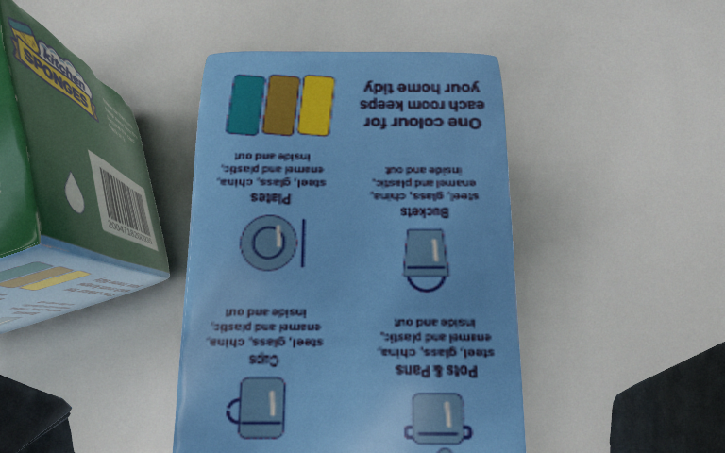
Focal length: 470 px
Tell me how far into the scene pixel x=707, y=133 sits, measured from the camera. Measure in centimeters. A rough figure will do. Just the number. 18
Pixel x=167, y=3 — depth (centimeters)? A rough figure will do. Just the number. 19
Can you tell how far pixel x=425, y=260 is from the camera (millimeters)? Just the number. 100
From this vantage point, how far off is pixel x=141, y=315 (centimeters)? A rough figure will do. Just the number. 16
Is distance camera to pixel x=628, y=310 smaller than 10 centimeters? Nope.
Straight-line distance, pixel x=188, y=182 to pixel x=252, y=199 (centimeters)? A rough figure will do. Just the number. 8
